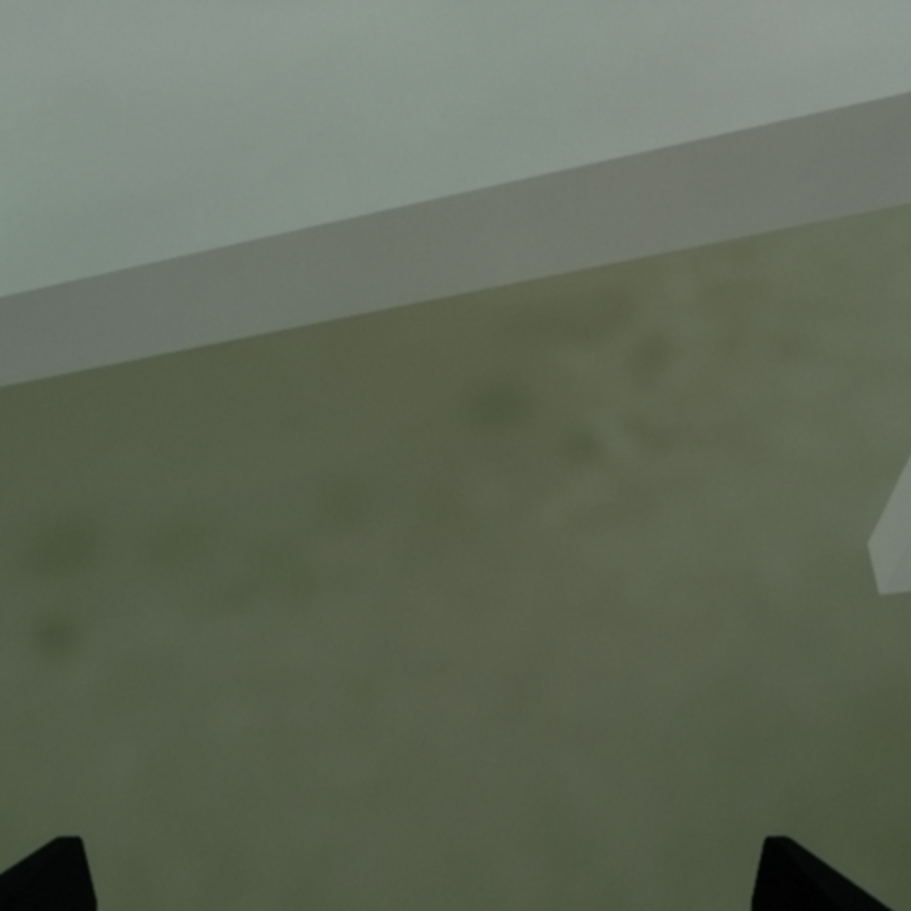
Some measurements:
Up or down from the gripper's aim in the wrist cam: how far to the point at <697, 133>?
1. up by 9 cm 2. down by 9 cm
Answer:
1
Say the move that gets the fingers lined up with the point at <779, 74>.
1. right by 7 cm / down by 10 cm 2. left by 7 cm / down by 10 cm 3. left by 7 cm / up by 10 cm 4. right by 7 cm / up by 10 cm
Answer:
4
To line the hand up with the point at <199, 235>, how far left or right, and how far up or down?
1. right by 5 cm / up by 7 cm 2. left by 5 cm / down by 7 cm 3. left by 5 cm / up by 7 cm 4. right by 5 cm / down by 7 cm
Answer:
3
